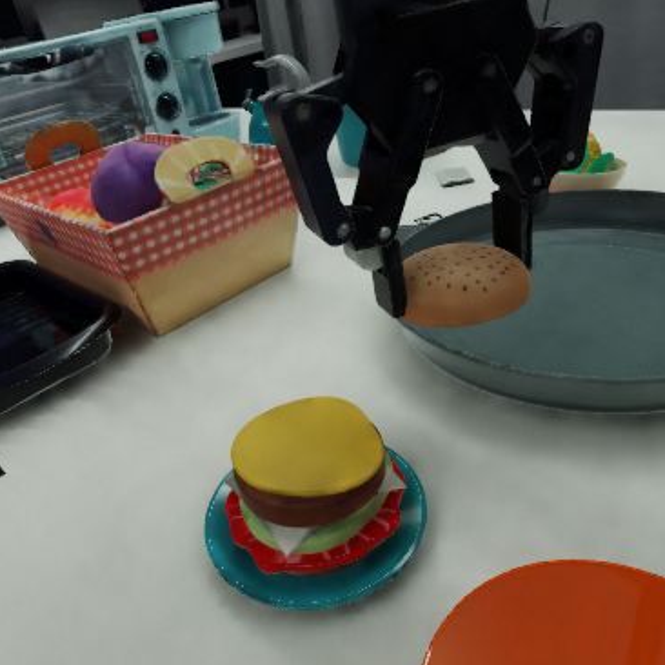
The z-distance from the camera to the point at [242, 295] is 487 mm.
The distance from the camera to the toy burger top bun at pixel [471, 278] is 256 mm.
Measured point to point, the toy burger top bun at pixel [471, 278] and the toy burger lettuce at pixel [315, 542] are 127 mm apart.
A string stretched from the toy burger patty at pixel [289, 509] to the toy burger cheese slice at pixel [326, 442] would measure 34 mm.
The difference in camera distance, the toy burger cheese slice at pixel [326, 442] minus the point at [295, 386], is -120 mm.
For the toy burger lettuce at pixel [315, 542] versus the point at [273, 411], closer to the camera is the toy burger lettuce at pixel [315, 542].
